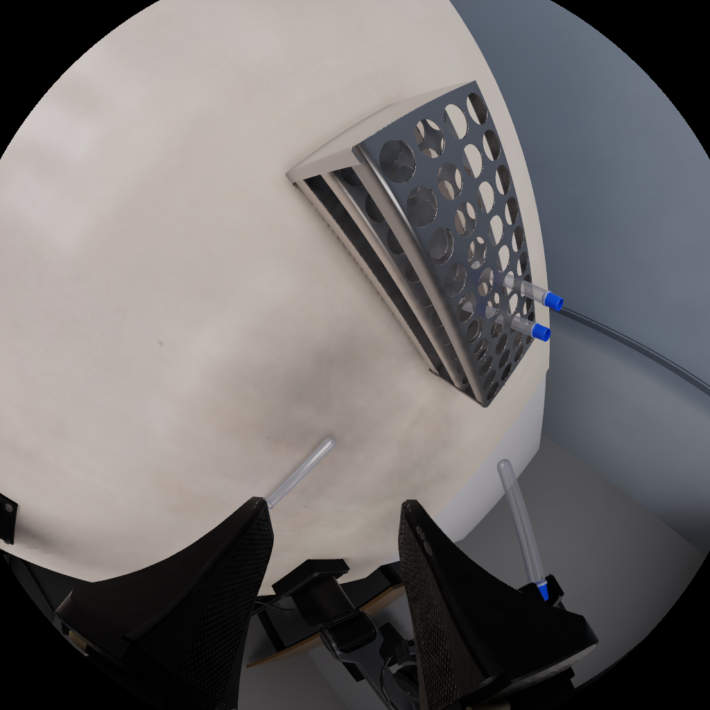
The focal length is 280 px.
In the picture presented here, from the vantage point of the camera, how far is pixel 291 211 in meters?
0.169

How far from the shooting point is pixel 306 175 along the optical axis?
0.136m

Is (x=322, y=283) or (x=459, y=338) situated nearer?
(x=459, y=338)

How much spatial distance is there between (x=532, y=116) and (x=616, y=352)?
82.1 cm

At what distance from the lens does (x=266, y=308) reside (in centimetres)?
19.1

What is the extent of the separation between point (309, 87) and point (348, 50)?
0.054 meters

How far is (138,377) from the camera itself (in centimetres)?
15.5

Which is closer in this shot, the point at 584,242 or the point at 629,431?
the point at 584,242

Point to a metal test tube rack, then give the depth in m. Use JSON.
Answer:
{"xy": [403, 227], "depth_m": 0.122}

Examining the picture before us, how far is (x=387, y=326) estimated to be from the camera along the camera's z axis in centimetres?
26.3

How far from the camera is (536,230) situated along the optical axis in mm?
353

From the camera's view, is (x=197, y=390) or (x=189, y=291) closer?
(x=189, y=291)

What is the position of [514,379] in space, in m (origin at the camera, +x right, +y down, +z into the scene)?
(0.348, 0.054, 0.540)

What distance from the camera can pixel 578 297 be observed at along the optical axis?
0.701 meters

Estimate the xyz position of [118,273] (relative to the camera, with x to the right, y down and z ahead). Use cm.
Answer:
(-14.4, -5.0, 12.3)

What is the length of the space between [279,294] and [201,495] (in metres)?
0.211

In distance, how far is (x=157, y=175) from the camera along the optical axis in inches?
4.38

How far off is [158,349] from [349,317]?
0.152m
